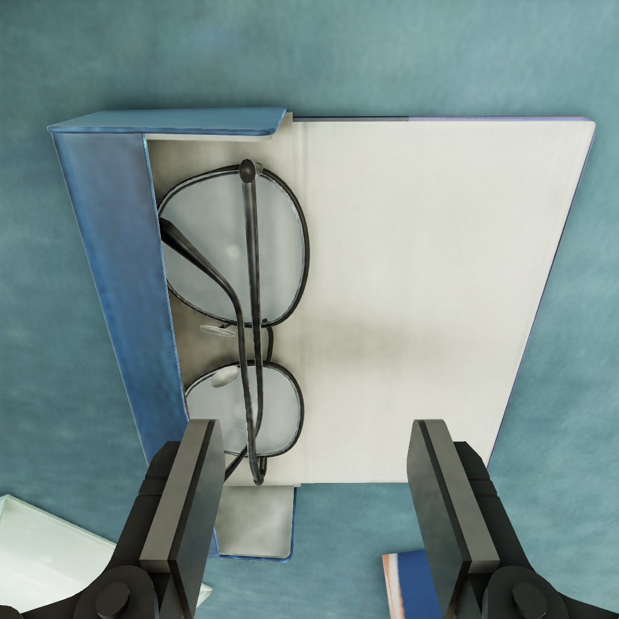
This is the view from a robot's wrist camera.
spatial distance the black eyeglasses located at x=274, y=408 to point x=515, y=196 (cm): 11.7
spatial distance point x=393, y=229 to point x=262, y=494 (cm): 13.6
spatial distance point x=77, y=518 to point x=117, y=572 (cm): 18.1
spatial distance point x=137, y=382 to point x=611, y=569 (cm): 28.5
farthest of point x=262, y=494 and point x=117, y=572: point x=262, y=494
